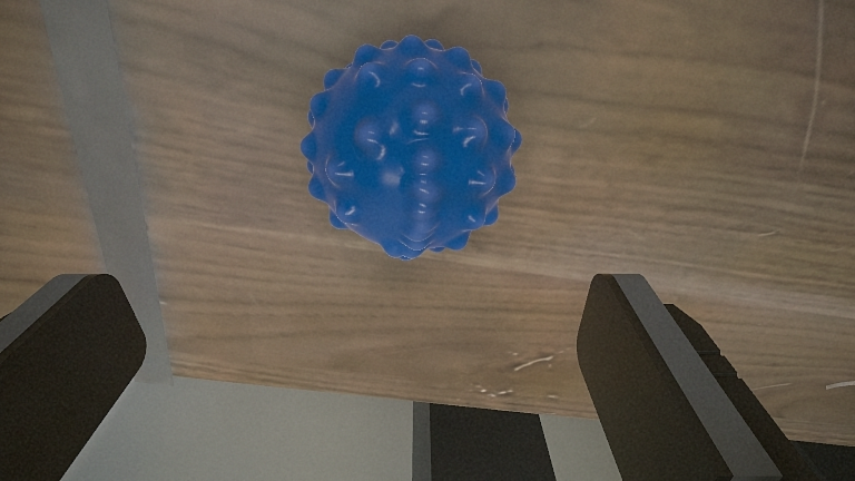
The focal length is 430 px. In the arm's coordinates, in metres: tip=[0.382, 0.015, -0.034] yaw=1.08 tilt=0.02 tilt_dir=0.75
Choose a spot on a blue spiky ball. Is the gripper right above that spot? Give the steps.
Blue spiky ball: pixel (394, 139)
Spot straight below the gripper: (374, 221)
Offset right in the picture ≈ 0.007 m
Offset up in the picture ≈ 0.022 m
Picture right, in the arm's axes = (cos(yaw), sin(yaw)) = (cos(1.08), sin(1.08)) = (0.471, 0.882)
Picture up, in the arm's axes = (-sin(yaw), cos(yaw)) = (-0.882, 0.471)
Move = offset right × picture right + offset up × picture up = 0.007 × (0.471, 0.882) + 0.022 × (-0.882, 0.471) = (-0.016, 0.017) m
New position = tip + move = (0.382, 0.015) + (-0.016, 0.017) = (0.366, 0.032) m
Length of the move = √((-0.016)² + 0.017²) = 0.023 m
Lined up (within 0.02 m)? 0.023 ≥ 0.02, so no
